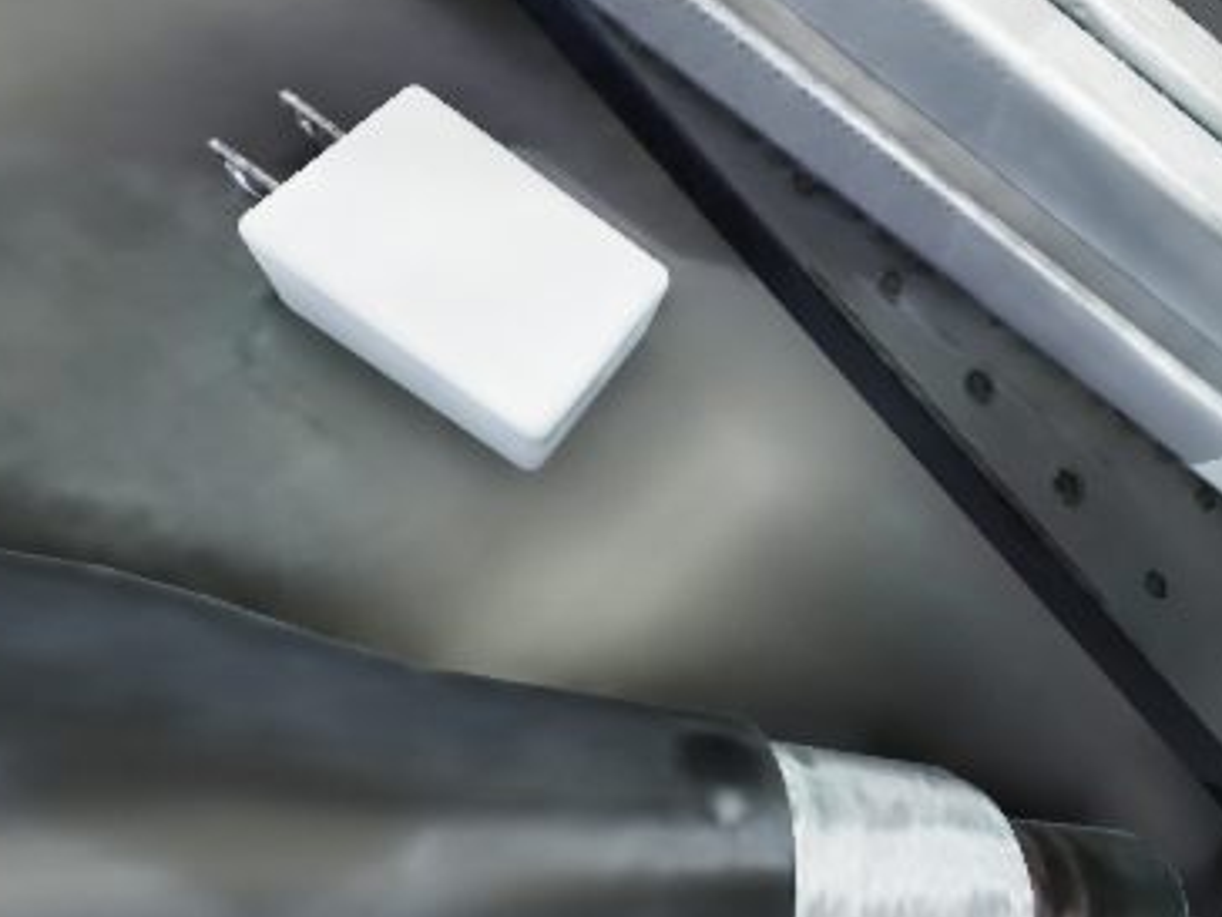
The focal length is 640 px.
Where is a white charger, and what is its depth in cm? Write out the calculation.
Position in the image: (481, 243)
Edges: (346, 345), (496, 143)
Apparent size = √((496 - 346)² + (345 - 143)²) = 252 px
True size ≈ 3.7 cm
Distance from the camera = focal length × true size / apparent size = 640 × 3.7 / 252 = 9.4 cm
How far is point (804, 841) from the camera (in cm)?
7.1
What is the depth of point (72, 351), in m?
0.090
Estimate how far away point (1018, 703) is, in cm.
12.0
